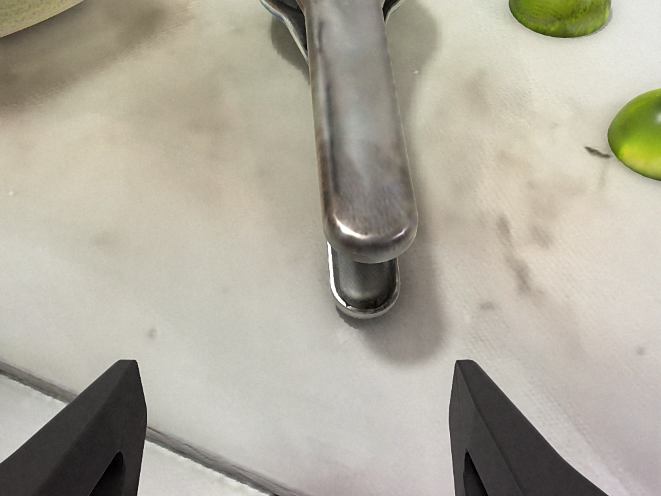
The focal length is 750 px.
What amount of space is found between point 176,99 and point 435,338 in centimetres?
14.6

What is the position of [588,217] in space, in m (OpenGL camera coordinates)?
(0.092, 0.011, -0.270)

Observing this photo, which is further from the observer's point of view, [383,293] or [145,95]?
[145,95]

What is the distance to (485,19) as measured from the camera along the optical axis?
0.336m

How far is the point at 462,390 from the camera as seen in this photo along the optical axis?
0.383ft

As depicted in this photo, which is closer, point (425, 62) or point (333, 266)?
point (333, 266)

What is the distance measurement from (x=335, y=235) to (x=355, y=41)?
7.7 centimetres

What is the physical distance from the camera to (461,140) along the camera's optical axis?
0.958ft

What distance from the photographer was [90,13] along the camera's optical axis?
1.113ft

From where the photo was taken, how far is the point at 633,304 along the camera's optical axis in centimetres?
24.8

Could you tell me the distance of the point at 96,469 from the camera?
4.08 inches

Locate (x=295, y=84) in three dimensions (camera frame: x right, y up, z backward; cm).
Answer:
(-1.4, 6.7, -31.1)

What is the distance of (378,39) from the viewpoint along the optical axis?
0.813 ft

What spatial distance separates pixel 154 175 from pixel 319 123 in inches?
3.29

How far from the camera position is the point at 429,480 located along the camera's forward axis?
21.4 centimetres

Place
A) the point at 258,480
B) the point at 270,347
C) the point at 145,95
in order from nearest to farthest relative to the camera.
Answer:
the point at 258,480
the point at 270,347
the point at 145,95

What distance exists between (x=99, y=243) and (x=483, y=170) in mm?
142
